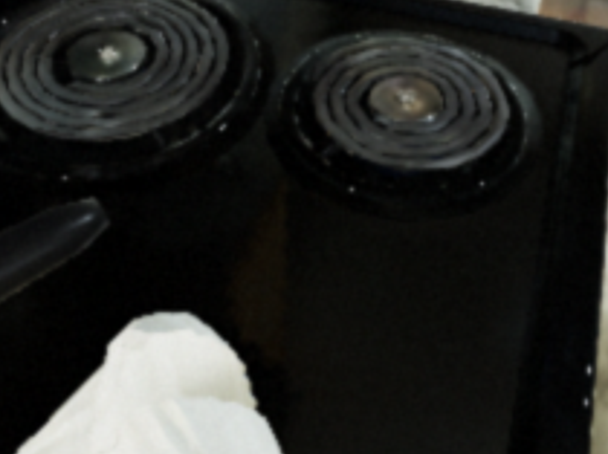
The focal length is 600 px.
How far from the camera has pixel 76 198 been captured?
0.40 meters

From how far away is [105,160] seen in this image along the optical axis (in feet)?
1.48

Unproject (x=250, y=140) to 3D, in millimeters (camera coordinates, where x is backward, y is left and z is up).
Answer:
(-441, 40, 60)

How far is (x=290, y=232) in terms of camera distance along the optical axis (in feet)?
1.28

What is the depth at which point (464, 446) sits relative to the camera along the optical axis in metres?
0.30

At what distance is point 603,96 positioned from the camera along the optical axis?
18.42 inches

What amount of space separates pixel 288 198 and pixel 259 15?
20.7 centimetres

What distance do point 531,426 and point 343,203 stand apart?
180 millimetres

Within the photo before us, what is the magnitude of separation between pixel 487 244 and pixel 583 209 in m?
0.07

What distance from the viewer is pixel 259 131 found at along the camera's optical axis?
447 mm

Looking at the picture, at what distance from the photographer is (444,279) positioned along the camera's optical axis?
0.37 metres

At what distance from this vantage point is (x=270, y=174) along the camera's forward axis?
0.42m

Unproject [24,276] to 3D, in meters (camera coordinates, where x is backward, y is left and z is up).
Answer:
(-0.247, 0.118, -0.022)

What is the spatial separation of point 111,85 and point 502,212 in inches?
11.60

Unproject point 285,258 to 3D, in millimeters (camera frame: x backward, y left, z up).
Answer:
(-376, 12, -22)

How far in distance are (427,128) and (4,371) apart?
314mm

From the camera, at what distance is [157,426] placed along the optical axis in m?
0.11
